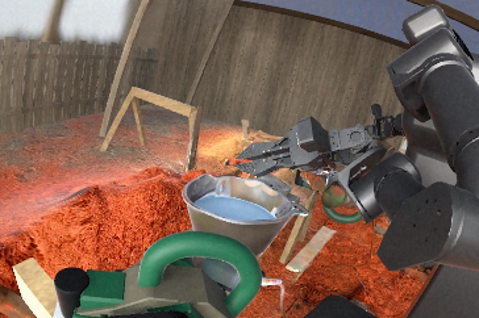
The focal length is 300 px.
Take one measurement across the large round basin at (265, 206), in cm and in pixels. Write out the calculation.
True size ≈ 22.7 cm
Edges: (183, 186), (282, 226)
Apparent size = √((282 − 183)² + (226 − 186)²) = 107 px
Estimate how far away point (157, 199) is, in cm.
122.7
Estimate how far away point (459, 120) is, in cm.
27.7
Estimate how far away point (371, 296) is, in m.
1.564
